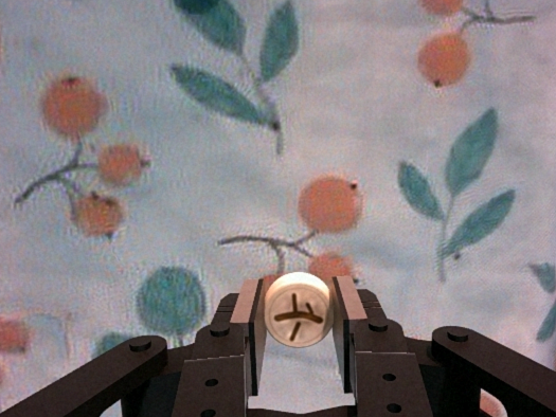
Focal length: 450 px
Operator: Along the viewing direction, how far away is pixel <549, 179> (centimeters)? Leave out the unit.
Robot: 19.3
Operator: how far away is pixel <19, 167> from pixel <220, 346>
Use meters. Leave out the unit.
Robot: 0.152
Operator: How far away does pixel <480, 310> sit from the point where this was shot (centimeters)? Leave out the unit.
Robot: 20.7
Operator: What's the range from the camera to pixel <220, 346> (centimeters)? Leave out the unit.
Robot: 10.7
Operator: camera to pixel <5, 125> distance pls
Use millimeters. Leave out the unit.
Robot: 203
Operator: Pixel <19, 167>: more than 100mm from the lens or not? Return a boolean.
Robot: True
